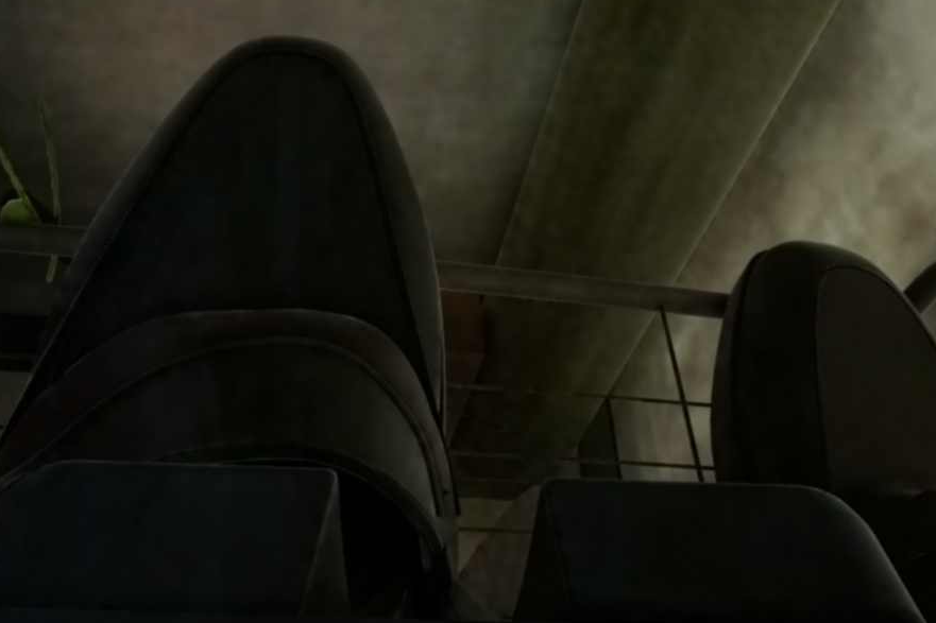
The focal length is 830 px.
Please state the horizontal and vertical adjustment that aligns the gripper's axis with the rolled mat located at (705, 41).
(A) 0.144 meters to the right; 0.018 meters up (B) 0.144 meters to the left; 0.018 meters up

(A) 0.144 meters to the right; 0.018 meters up

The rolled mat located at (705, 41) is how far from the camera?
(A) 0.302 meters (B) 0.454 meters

(B) 0.454 meters

